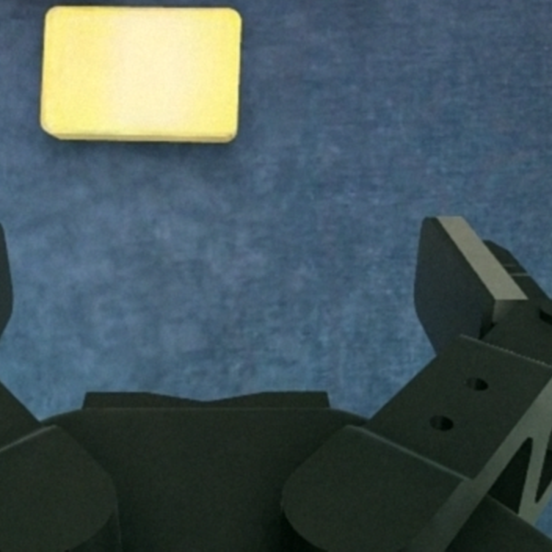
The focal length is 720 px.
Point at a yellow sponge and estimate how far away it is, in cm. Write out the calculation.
Location: (85, 79)
Endpoints: (42, 73), (238, 75)
Size in pixels = sqrt((238 - 42)**2 + (75 - 73)**2) = 196 px
True size ~ 11.1 cm
Distance from the camera = focal length * true size / size in pixels = 720 * 11.1 / 196 = 40.8 cm
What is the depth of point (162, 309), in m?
0.43
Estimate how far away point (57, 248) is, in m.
0.44
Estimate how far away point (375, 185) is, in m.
0.43
